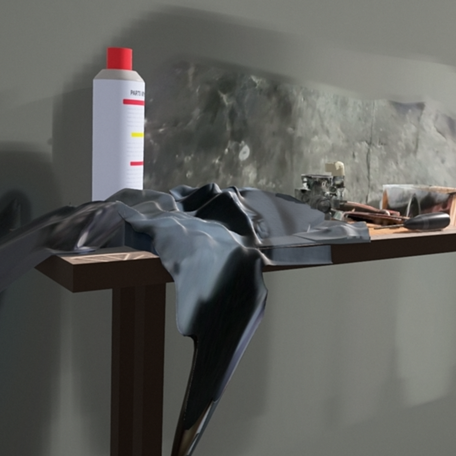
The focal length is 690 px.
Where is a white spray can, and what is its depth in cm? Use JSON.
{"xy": [112, 112], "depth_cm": 89.0}
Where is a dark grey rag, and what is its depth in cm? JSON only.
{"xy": [34, 237], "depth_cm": 78.3}
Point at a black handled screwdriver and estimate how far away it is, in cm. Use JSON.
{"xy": [425, 222], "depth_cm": 104.9}
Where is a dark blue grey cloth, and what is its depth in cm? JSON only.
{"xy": [181, 233], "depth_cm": 77.8}
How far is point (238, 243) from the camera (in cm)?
81.5
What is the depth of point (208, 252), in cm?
77.6
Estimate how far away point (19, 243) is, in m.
0.78
